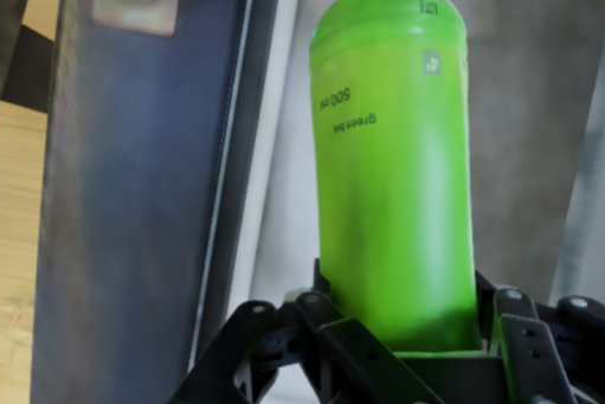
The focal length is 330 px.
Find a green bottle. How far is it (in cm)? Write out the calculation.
Location: (410, 237)
Opposite edges: (316, 172), (468, 164)
Span in pixels = √((468 − 316)² + (172 − 164)²) = 152 px
Physical span ≈ 5.7 cm
Depth = focal length × physical span / span in pixels = 330 × 5.7 / 152 = 12.4 cm
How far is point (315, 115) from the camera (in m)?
0.140
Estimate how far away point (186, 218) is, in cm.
19.0
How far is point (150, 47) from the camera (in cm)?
18.6
